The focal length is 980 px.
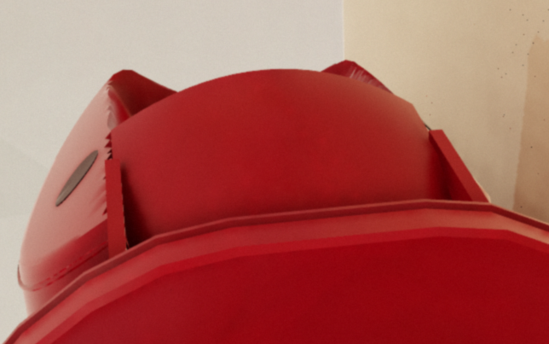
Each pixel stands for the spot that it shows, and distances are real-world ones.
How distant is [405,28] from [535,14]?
52 millimetres

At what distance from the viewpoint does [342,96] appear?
0.139m

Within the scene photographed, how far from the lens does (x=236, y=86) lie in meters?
0.140

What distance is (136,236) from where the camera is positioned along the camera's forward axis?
12.4 centimetres

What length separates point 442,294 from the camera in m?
0.106

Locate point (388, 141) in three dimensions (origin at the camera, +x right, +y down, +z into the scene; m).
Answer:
(0.015, -0.004, 0.133)

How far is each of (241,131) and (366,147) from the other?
0.055 feet

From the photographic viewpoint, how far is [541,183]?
16.7cm

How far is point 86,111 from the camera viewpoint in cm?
17.6

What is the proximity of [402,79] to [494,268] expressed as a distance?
115 millimetres

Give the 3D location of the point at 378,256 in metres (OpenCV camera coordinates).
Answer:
(0.011, 0.009, 0.101)

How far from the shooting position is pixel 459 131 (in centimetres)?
19.3

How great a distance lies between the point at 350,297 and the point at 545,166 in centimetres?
7.3

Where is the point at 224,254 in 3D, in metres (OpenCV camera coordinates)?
(-0.005, 0.008, 0.098)

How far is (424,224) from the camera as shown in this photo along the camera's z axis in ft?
0.334

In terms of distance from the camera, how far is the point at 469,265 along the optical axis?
104 millimetres

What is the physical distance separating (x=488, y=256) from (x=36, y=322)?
0.159ft
